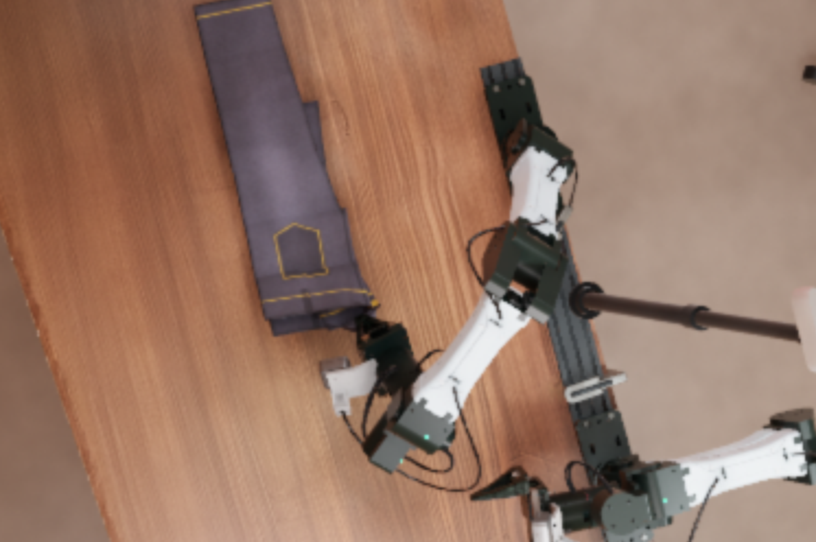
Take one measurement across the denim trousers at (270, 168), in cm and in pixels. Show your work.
Physical size ≈ 13.1 cm
Opposite edges: (234, 177), (325, 156)
Apparent size = √((325 - 234)² + (177 - 156)²) = 93 px
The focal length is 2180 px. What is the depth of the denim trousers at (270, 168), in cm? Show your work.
Distance = focal length · physical size / apparent size = 2180 · 13.1 / 93 = 307.1 cm
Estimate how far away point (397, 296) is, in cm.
309.1
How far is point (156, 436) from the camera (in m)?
3.031
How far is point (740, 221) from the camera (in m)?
3.984
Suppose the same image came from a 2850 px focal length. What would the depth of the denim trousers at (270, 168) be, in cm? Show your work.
Distance = focal length · physical size / apparent size = 2850 · 13.1 / 93 = 401.5 cm
